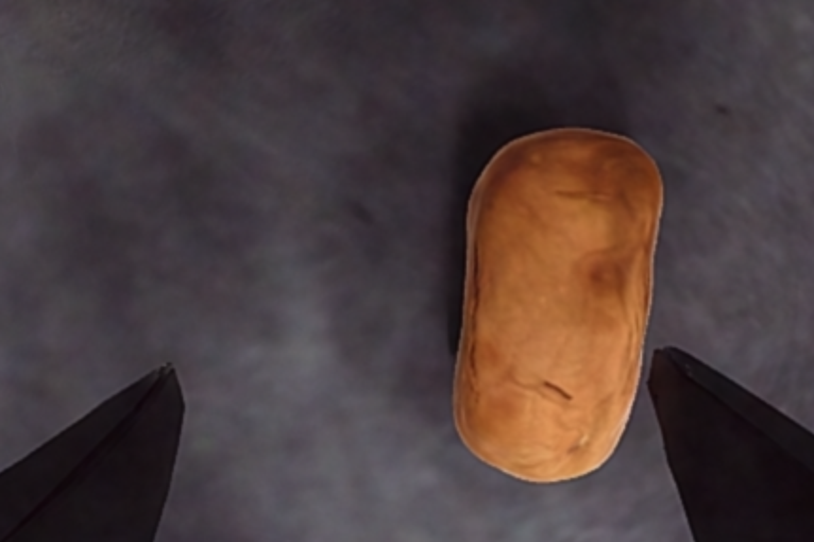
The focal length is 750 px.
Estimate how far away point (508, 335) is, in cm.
16.9
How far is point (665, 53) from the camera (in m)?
0.20
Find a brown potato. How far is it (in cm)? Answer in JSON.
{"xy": [520, 320], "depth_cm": 16.7}
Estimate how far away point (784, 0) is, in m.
0.19
